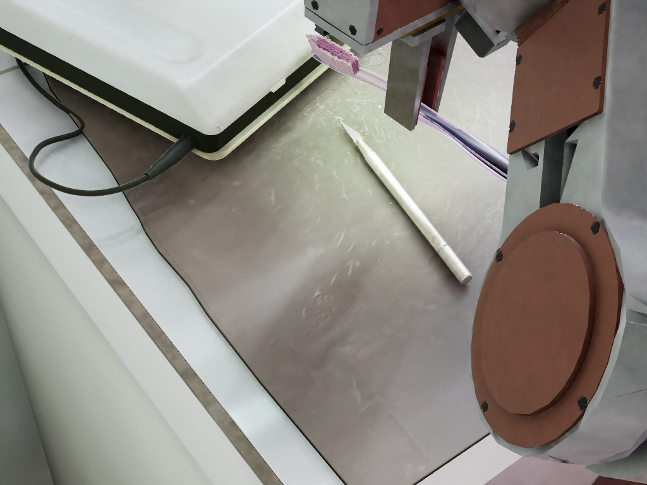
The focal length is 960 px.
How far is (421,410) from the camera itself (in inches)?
19.41

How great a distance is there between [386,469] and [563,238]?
0.237m

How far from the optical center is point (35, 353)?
913 millimetres

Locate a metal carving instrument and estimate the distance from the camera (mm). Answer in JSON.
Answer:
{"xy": [464, 276], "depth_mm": 546}

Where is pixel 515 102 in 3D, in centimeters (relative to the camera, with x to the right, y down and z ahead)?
(6.1, -4.5, 30.6)

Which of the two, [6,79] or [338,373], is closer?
[338,373]

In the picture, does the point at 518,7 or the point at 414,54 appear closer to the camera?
the point at 518,7

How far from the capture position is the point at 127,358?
583mm

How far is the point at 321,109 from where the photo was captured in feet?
2.132

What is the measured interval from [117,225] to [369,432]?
20.1cm

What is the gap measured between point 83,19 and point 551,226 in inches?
15.91

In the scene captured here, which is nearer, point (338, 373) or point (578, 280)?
point (578, 280)

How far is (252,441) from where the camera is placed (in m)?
0.479

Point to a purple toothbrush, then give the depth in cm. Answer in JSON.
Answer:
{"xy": [490, 159], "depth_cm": 54.0}

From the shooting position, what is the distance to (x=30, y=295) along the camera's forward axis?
2.647 ft

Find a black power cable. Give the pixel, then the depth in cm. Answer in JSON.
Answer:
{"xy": [36, 84], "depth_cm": 64.8}

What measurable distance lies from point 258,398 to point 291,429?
2.5 centimetres

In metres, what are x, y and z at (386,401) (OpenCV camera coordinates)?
(0.033, 0.082, 0.495)

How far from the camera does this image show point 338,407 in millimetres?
491

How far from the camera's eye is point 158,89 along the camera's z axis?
1.853ft
